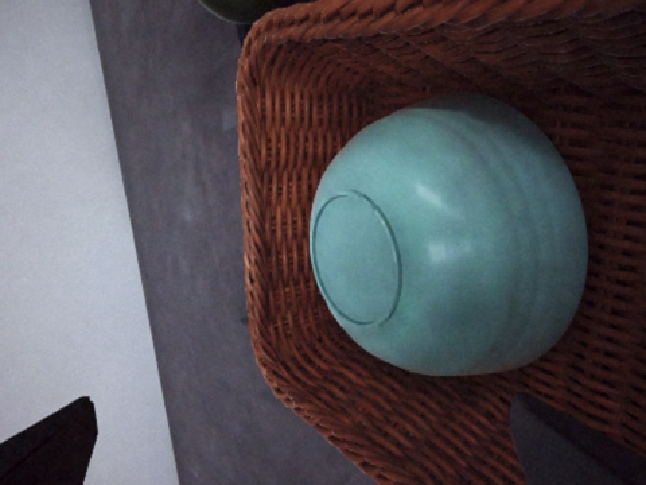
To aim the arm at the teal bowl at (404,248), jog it four centimetres to the right and one centimetre up.
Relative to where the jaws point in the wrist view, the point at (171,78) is six centimetres up.
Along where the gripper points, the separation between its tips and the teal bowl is eight centimetres.
